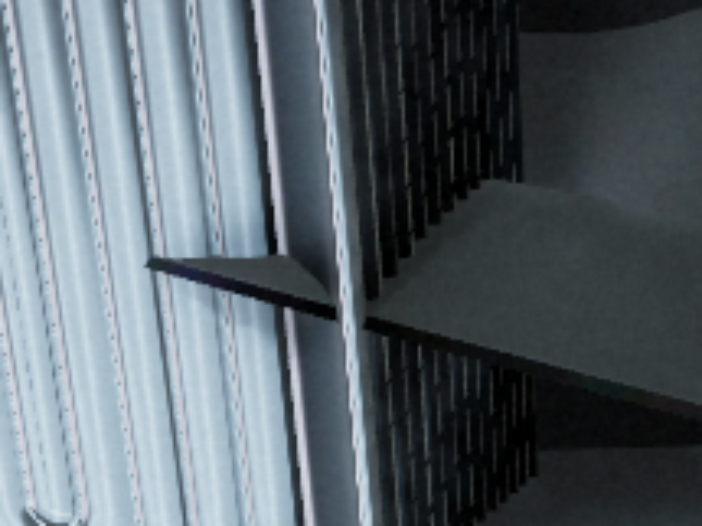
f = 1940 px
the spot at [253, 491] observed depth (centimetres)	23.4
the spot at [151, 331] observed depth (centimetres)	23.0
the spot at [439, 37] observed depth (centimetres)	22.5
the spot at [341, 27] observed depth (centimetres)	18.9
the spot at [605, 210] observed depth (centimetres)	23.3
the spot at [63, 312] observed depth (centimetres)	23.2
